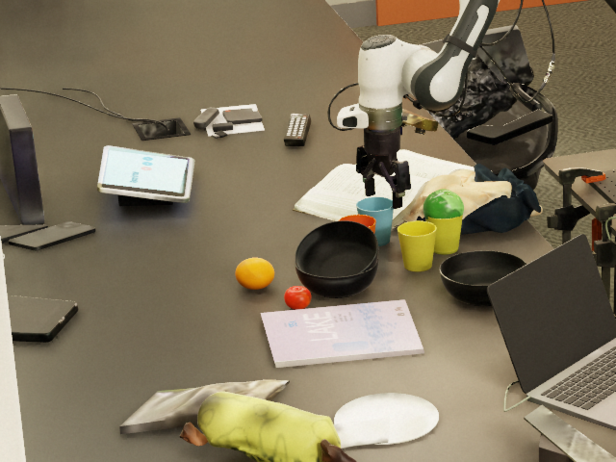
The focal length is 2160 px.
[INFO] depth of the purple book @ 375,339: 400 centimeters
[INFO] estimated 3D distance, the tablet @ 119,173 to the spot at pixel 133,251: 31 centimeters
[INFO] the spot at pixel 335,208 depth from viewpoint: 458 centimeters
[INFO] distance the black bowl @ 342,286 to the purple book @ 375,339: 19 centimeters
